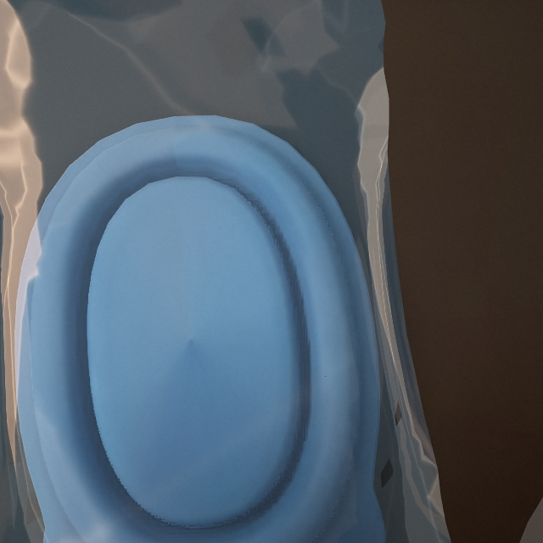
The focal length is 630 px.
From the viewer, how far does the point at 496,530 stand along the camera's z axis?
163 millimetres

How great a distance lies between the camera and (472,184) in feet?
0.60

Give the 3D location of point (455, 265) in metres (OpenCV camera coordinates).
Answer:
(0.052, -0.002, 0.178)

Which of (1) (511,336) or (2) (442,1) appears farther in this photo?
(2) (442,1)

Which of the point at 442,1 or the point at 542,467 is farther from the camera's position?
the point at 442,1

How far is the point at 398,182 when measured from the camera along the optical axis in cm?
18.4

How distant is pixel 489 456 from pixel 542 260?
0.06 m

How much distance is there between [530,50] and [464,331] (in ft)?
0.30

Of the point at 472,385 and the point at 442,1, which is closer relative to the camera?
the point at 472,385

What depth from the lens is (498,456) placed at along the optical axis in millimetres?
167

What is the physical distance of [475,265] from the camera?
178 mm

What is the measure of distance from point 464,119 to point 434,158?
16 millimetres

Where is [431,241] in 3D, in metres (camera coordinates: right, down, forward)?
(0.046, -0.009, 0.180)

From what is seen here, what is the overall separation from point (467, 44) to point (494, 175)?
43 millimetres

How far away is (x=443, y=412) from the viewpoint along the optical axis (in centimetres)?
17.0

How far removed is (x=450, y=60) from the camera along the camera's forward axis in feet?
0.63

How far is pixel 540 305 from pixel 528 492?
0.05 metres

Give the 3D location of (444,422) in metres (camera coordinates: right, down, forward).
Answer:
(0.047, 0.041, 0.169)

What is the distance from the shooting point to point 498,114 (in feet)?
0.62

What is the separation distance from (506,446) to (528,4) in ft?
0.44

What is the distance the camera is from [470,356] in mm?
173
